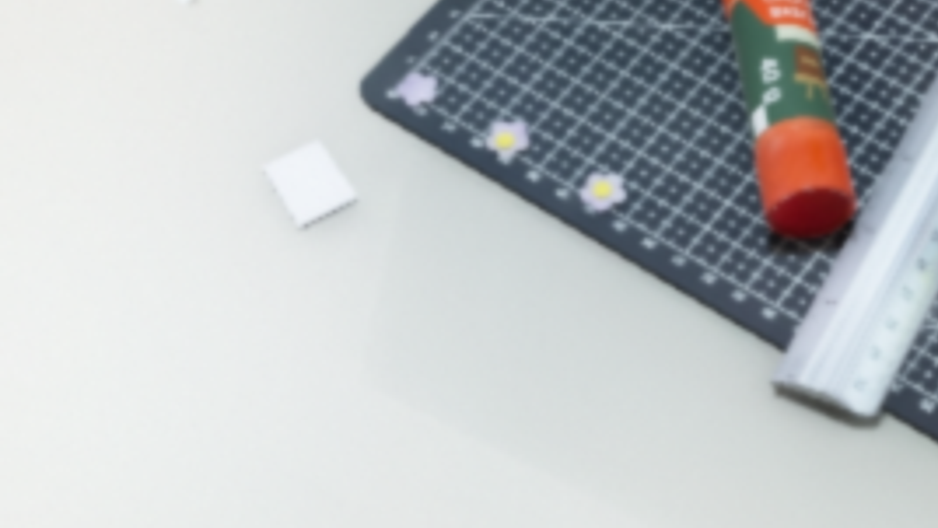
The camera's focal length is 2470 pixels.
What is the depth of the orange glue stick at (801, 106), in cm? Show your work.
Actual span ≈ 2.3 cm
Opposite edges: (749, 117), (832, 101)
Span in pixels = √((832 - 749)² + (117 - 101)²) = 85 px
Depth = focal length × actual span / span in pixels = 2470 × 2.3 / 85 = 66.8 cm
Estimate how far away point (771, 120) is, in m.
0.666
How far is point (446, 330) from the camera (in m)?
0.667
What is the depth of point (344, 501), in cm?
64.1
